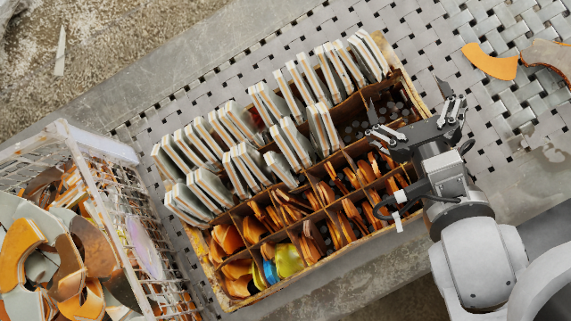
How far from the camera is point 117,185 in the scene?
1.136m

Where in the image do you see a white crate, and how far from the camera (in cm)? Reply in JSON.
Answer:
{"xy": [115, 153], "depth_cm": 117.5}

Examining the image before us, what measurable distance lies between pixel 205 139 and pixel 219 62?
0.824 feet

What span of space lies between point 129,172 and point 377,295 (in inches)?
19.28

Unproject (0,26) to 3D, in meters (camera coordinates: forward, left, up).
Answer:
(1.703, 0.712, 0.335)

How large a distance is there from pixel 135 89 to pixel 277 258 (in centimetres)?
45.0

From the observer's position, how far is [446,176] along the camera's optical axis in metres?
0.711

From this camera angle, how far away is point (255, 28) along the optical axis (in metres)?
1.262

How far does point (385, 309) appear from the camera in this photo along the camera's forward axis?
4.950ft

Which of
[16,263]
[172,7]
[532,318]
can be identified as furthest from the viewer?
[172,7]

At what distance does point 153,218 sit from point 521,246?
2.299 feet

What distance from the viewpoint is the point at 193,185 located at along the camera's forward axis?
3.425ft

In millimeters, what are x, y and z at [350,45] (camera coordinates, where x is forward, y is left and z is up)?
(1050, -100, 177)

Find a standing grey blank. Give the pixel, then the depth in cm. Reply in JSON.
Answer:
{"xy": [318, 131], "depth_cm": 103.6}

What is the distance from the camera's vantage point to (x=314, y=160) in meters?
1.135

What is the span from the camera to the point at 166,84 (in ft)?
4.226

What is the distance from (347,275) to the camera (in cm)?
116.5

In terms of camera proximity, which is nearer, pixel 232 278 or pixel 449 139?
pixel 449 139

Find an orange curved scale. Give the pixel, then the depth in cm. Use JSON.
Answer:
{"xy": [266, 252], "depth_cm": 108.3}

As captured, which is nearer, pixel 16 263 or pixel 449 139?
pixel 449 139
